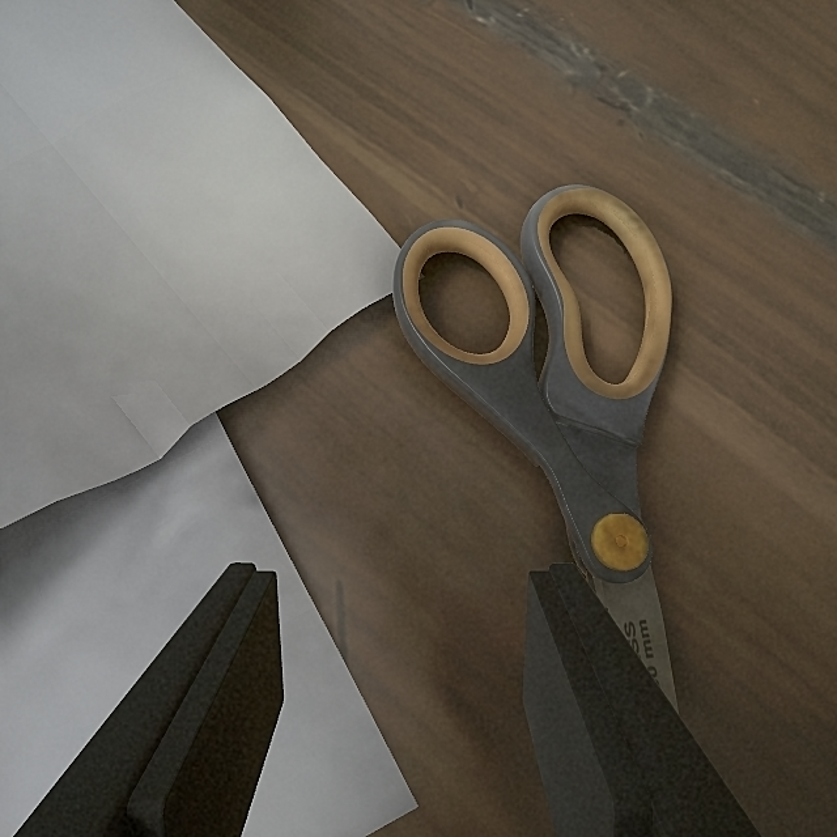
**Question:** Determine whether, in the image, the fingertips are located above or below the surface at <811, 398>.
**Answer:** Below

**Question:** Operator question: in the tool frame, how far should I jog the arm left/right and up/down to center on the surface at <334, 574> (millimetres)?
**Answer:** 21 left; 28 down

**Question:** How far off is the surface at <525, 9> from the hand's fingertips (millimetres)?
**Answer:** 232

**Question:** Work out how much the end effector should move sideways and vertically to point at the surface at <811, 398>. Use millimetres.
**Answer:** 120 right; 17 up

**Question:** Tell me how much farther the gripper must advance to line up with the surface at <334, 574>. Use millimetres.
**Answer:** 71

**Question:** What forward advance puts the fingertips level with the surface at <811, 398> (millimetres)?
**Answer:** 96

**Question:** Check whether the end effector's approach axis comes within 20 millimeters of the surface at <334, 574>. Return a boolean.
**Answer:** False

